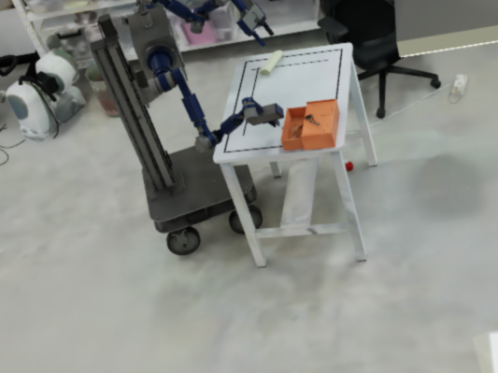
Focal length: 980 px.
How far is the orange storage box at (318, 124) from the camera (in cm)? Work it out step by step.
Physical size ≈ 25.6 cm
Edge pixels: (282, 128), (338, 122)
Apparent size = sqrt((338 - 282)^2 + (128 - 122)^2) = 56 px
Depth = focal length * physical size / apparent size = 980 * 25.6 / 56 = 448.0 cm
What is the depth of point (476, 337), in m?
4.39
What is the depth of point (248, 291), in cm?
491.8
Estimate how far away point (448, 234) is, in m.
4.89
